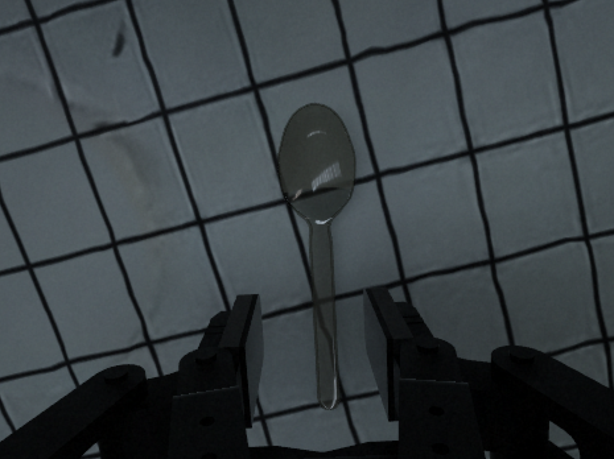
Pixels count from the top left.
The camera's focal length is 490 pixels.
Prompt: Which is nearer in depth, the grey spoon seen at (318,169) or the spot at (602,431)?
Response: The spot at (602,431) is in front.

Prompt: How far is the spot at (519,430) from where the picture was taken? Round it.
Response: Estimated at 0.10 m.

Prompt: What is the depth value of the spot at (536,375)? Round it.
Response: Maybe 0.10 m.

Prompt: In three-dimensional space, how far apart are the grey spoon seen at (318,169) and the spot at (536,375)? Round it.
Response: 0.12 m

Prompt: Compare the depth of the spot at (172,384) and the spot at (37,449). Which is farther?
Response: The farther one is the spot at (172,384).

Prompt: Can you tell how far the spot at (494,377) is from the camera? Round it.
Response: Estimated at 0.11 m.

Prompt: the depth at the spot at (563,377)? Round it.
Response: Roughly 0.10 m from the viewpoint.

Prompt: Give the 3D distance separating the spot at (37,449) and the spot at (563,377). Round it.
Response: approx 0.10 m

